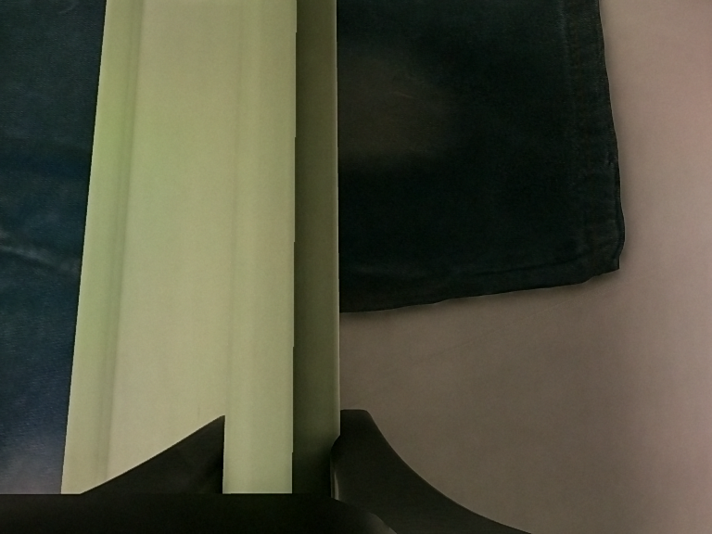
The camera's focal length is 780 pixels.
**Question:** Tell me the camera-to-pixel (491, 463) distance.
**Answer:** Around 37.6 centimetres.

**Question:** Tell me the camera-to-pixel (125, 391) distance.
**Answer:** Around 28.0 centimetres.

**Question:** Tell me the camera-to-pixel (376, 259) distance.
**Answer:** Around 39.8 centimetres.

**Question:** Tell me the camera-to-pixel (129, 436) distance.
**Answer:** Around 26.0 centimetres.

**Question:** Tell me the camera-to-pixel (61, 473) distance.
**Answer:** Around 35.2 centimetres.

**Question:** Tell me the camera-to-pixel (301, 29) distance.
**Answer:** Around 11.0 centimetres.

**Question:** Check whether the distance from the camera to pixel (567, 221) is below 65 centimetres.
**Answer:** Yes.

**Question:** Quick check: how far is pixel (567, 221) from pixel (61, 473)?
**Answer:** Around 27.7 centimetres.

